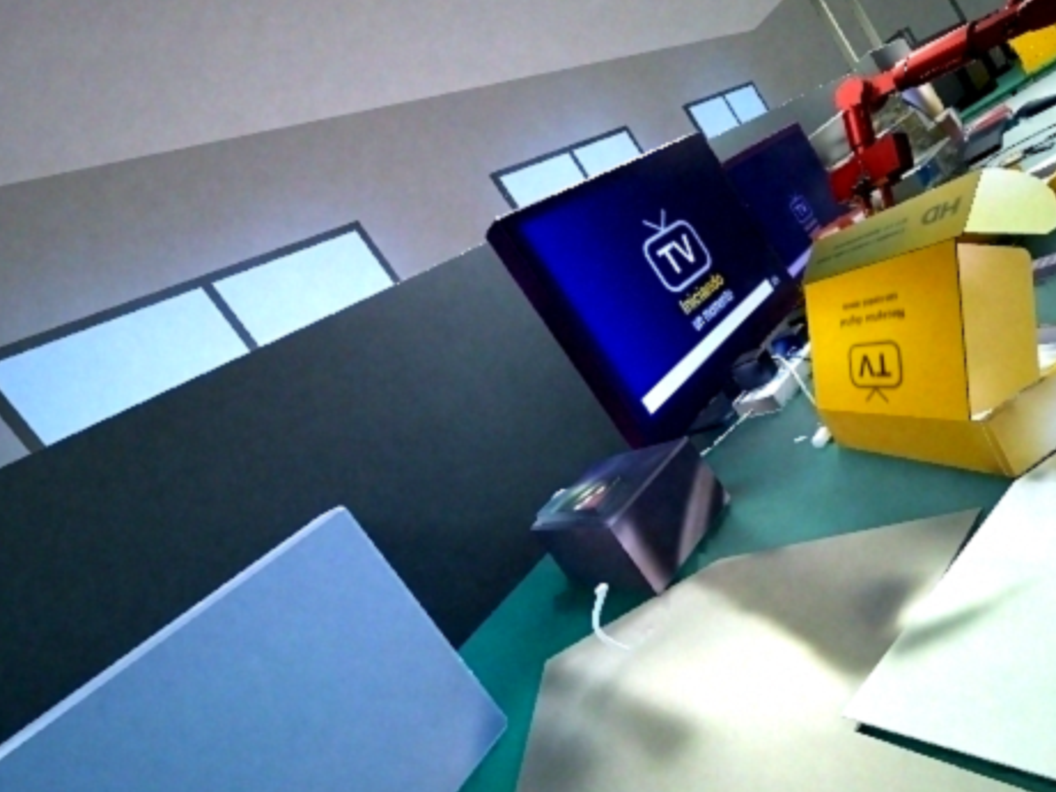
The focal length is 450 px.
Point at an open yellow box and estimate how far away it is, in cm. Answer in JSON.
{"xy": [953, 308], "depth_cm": 40.9}
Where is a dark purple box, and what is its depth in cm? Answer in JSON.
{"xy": [625, 538], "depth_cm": 55.8}
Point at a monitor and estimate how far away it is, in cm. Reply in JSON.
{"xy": [664, 329], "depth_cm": 85.6}
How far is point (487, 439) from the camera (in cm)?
91.4
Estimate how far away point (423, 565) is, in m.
0.794
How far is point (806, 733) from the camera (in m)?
0.326
